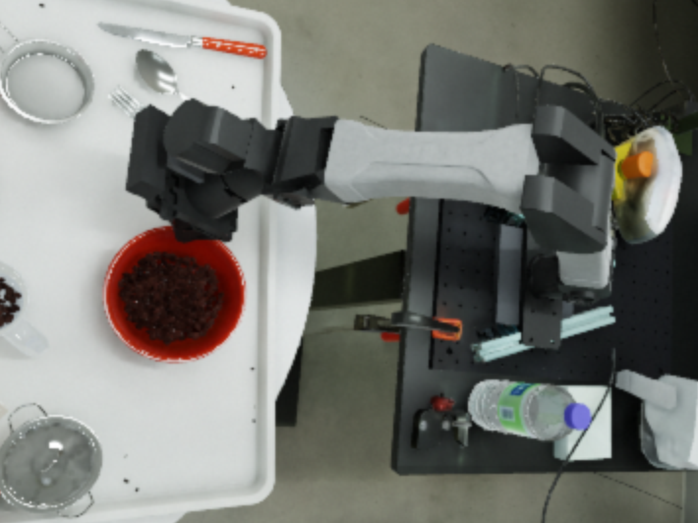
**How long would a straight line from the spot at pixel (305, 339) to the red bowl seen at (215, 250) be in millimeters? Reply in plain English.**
My estimate is 874 millimetres.

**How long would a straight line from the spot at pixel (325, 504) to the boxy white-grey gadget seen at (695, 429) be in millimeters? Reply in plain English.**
My estimate is 1019 millimetres.

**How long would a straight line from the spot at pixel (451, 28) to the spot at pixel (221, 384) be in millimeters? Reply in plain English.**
My estimate is 1470 millimetres.

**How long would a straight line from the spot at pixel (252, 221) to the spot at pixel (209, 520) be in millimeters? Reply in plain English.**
My estimate is 930 millimetres.

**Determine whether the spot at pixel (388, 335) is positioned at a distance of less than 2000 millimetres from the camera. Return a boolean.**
True

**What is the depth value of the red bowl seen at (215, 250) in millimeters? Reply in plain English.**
The camera is 828 millimetres from the red bowl seen at (215, 250).

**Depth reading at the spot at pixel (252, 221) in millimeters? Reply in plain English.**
Somewhere near 898 millimetres.

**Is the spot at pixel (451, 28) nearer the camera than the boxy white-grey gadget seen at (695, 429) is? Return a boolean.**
False

